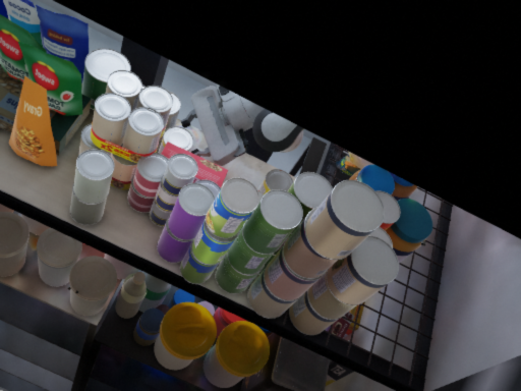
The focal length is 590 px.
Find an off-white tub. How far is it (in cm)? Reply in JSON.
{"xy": [93, 275], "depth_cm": 164.7}
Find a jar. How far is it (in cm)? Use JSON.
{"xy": [242, 347], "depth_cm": 177.0}
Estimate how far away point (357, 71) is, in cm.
71.9
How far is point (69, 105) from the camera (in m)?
1.322
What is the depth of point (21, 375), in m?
2.640
